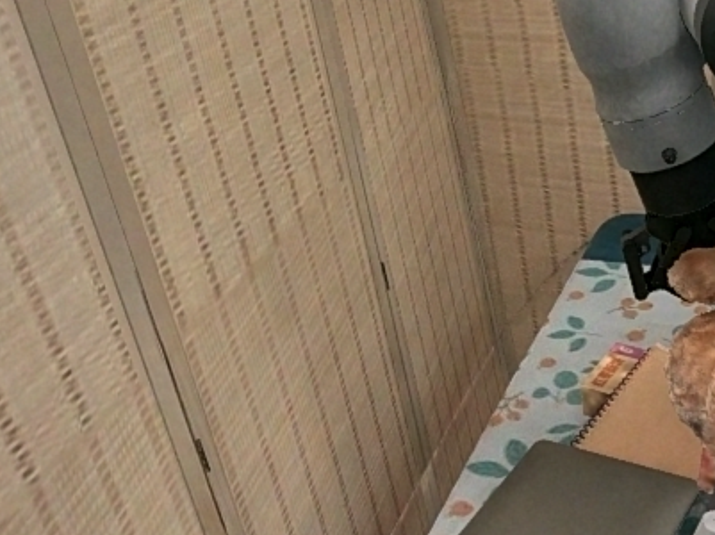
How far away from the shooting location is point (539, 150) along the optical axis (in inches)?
67.67

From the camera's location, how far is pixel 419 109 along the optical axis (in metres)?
1.60

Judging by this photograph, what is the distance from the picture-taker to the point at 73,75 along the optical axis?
77.0 centimetres

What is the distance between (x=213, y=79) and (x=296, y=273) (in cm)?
26.2

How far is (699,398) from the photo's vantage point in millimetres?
754

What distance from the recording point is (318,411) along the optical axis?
119.0 centimetres

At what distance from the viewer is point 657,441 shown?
1.08 meters

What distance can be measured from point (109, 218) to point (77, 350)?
106 mm

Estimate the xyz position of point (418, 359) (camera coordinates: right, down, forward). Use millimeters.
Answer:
(95, 141, 1538)

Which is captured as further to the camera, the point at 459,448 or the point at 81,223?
the point at 459,448

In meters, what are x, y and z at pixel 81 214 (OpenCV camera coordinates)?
(-0.206, -0.040, 0.785)

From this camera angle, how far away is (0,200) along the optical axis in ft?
2.32

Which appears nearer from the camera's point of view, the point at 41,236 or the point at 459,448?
the point at 41,236

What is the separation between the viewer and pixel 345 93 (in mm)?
1257

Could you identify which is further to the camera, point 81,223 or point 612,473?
point 612,473

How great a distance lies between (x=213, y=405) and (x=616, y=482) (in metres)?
0.43

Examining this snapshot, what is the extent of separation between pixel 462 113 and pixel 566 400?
0.69 m
